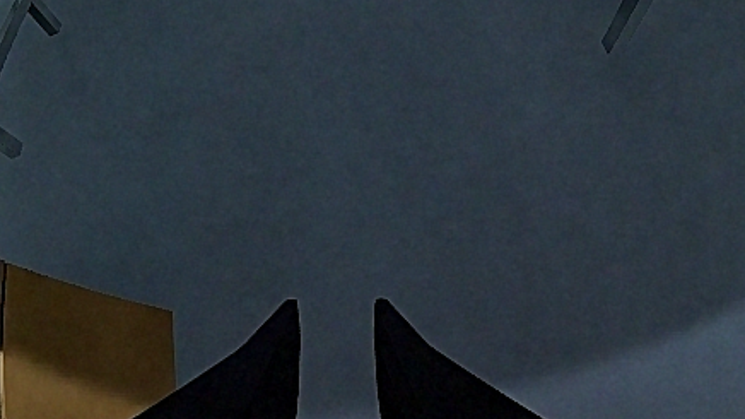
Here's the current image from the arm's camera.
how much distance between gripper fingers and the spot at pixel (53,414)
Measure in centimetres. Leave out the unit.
42.7
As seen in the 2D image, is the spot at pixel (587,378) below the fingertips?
yes
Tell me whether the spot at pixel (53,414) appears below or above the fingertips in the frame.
below
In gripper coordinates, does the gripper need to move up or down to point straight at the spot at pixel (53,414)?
down
